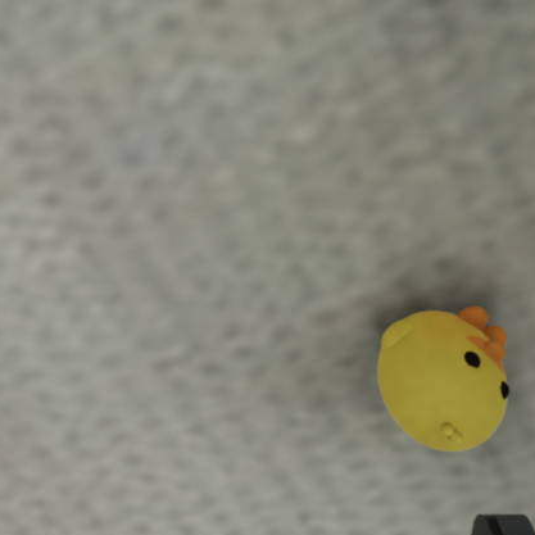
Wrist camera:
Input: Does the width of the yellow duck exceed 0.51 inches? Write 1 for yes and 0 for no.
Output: 1
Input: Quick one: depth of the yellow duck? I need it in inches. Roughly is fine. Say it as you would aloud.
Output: Eight inches
